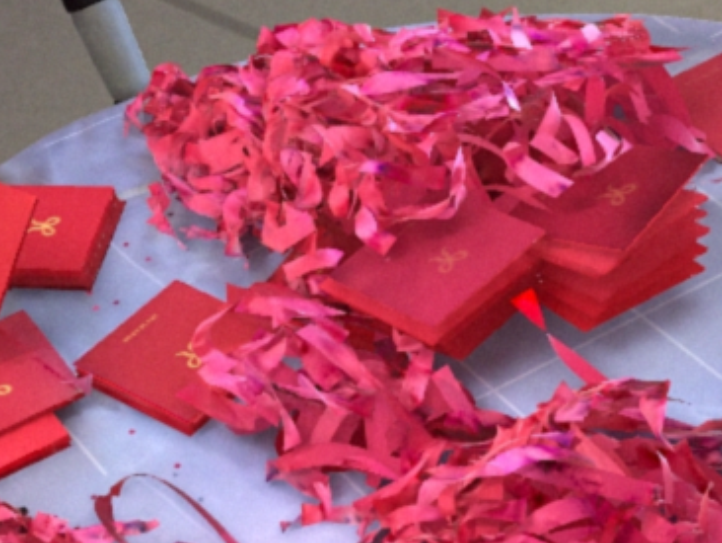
Looking through the camera, the dark red ribbon near (105, 500) is about 1.83 m away.
Of the spot at (24, 83) and the spot at (614, 249), the more distant from the viewpoint is the spot at (24, 83).
The straight-line distance between the dark red ribbon near (105, 500) and the spot at (387, 267) is 0.32 m.
The direct distance between the spot at (24, 83) and the spot at (369, 259) works out to 2.11 m.
